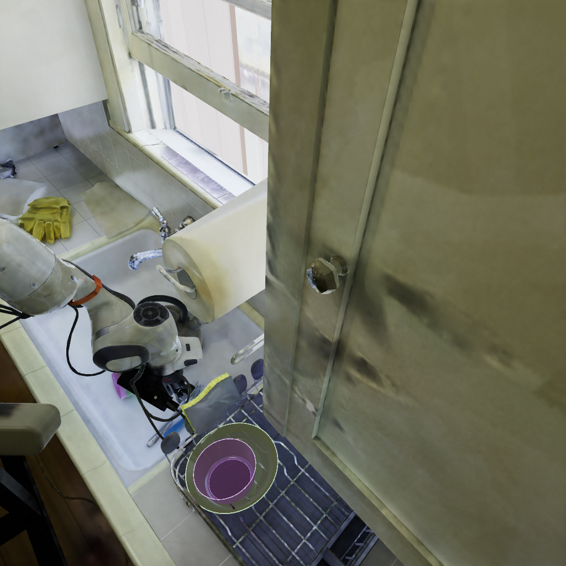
| the yellow rubber gloves at (x=50, y=223) / the window sash at (x=211, y=85) distance | 75.0 cm |
| the beige sheet at (x=111, y=210) to the sponge at (x=213, y=405) dist | 92.8 cm |
| estimated depth of the sponge at (x=213, y=405) | 86.7 cm |
| spatial distance the point at (x=71, y=544) to the point at (x=312, y=313) | 173.1 cm |
| the window sash at (x=211, y=85) rearward offset from the point at (x=553, y=535) | 67.1 cm |
| distance camera to the yellow rubber gloves at (x=50, y=223) | 139.5 cm |
